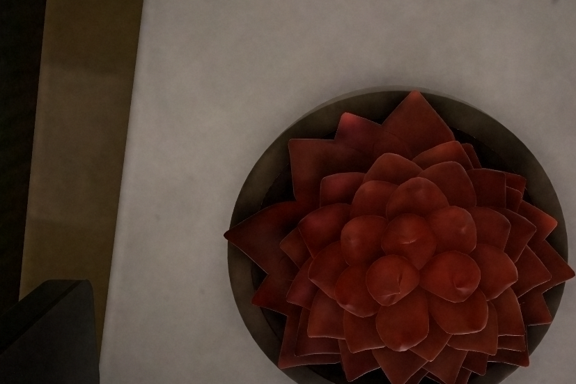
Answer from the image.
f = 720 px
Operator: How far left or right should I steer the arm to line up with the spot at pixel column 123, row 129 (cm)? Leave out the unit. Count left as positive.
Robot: 7.1
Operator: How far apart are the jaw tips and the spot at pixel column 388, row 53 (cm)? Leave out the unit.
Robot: 6.8
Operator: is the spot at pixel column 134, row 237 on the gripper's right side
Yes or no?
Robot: no
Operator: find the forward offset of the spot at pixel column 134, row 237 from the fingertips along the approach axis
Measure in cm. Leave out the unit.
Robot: 5.2
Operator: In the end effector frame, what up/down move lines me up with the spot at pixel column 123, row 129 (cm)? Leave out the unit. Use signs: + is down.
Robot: -2.3
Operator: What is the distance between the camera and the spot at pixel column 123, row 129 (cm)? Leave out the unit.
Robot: 22.0
